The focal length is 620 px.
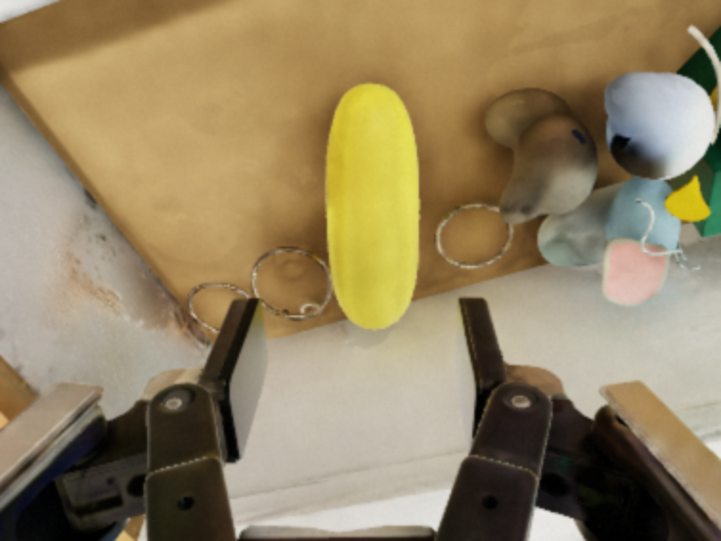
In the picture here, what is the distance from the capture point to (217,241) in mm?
238

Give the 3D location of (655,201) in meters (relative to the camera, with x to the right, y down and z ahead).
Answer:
(0.091, -0.021, 0.188)

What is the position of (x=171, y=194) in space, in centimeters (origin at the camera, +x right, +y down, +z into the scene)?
(-6.7, -2.7, 22.3)

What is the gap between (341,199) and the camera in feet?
0.648

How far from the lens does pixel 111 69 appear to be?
0.638 feet

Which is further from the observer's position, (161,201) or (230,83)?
(161,201)

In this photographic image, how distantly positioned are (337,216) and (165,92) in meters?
0.067

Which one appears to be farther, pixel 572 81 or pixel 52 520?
pixel 572 81

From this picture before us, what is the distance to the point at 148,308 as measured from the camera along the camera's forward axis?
246mm

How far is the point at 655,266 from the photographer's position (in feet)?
0.635

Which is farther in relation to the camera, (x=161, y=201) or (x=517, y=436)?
(x=161, y=201)

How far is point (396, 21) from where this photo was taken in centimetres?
19.0

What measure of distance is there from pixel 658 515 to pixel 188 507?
0.078m

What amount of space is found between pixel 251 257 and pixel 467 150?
3.62 inches

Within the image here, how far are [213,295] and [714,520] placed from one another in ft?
0.675

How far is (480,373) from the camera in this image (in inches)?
5.00

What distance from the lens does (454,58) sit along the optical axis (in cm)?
19.7
